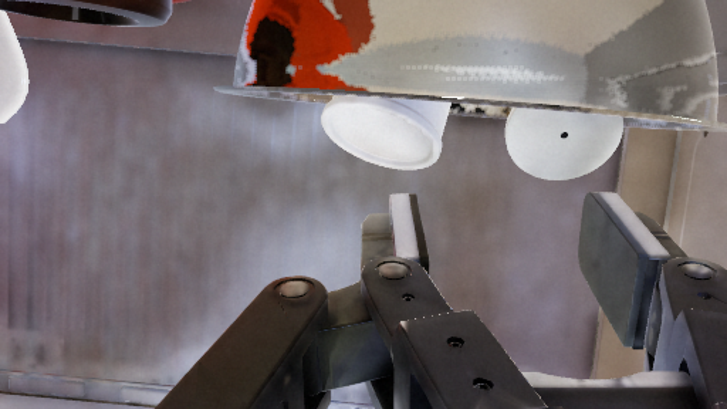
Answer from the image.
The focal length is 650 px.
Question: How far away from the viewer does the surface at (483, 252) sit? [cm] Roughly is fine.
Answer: Roughly 36 cm.

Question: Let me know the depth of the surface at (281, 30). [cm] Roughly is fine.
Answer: Roughly 19 cm.

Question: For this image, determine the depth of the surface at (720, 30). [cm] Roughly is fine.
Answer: Roughly 28 cm.

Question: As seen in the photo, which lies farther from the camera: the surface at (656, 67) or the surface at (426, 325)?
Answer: The surface at (656, 67).

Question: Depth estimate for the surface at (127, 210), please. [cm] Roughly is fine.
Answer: Roughly 36 cm.

